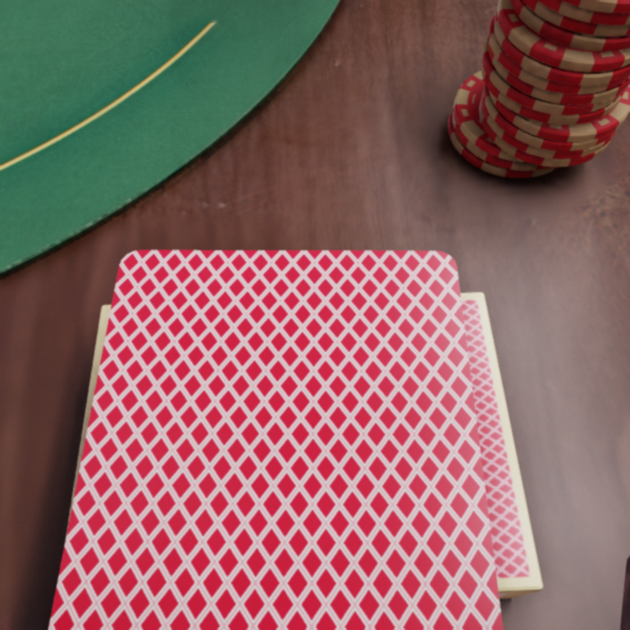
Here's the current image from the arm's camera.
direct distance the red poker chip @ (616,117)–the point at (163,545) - 16 centimeters
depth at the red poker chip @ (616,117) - 16 centimeters
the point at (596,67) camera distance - 15 centimeters
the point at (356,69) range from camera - 21 centimeters
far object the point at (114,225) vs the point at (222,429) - the point at (114,225)
